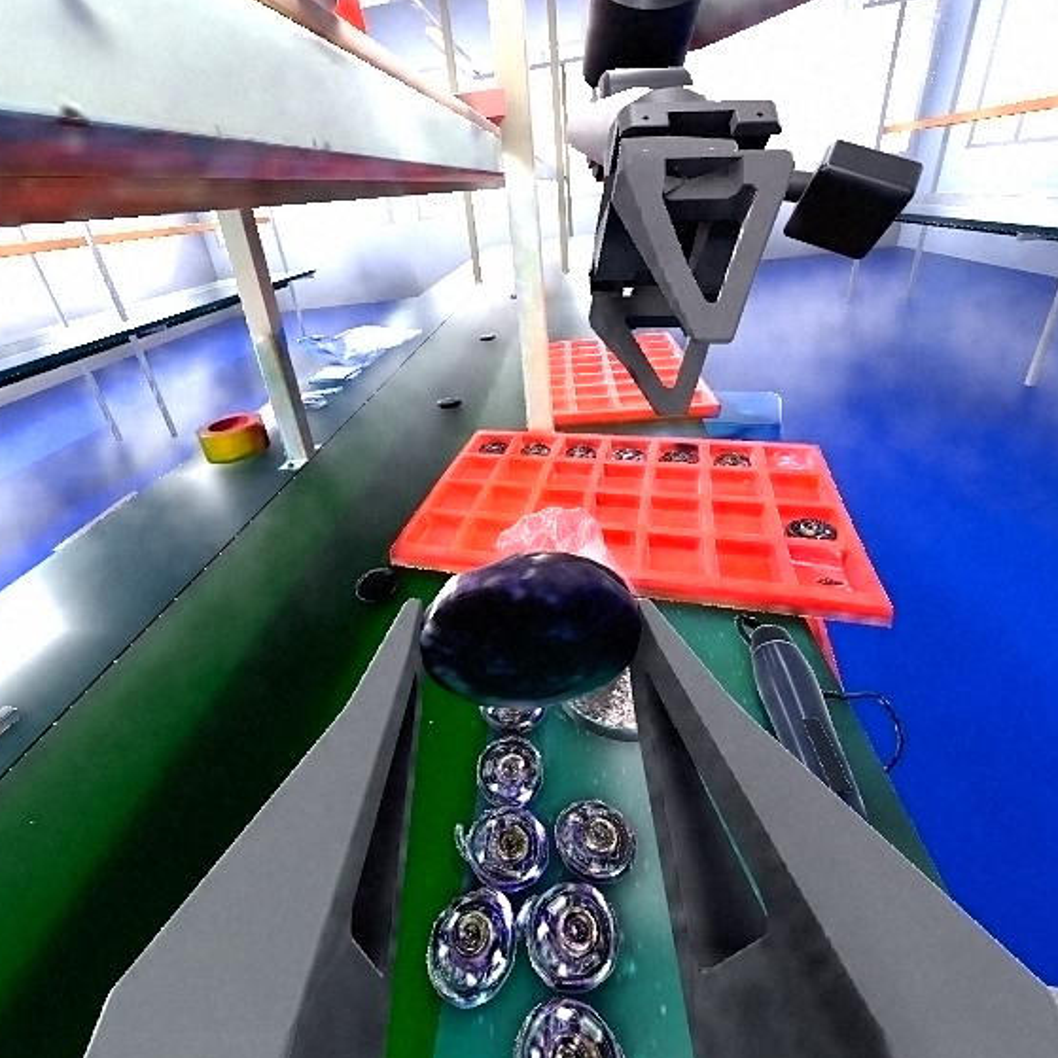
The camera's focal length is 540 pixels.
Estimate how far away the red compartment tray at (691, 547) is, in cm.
65.4
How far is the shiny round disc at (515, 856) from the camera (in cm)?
33.8
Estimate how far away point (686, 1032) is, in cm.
27.4
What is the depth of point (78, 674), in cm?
56.3
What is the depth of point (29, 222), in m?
0.473
